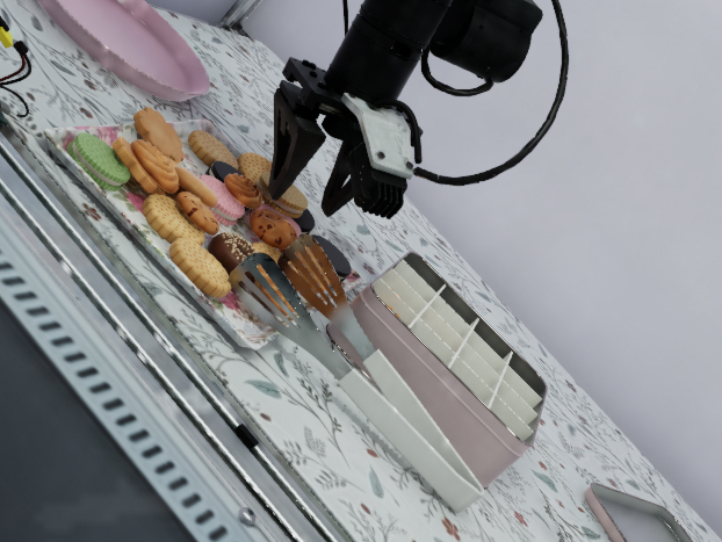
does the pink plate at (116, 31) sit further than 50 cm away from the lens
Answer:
Yes
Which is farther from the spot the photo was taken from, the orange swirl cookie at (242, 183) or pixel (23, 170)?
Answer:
The orange swirl cookie at (242, 183).
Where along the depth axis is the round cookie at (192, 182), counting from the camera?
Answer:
Somewhere near 79.2 cm.
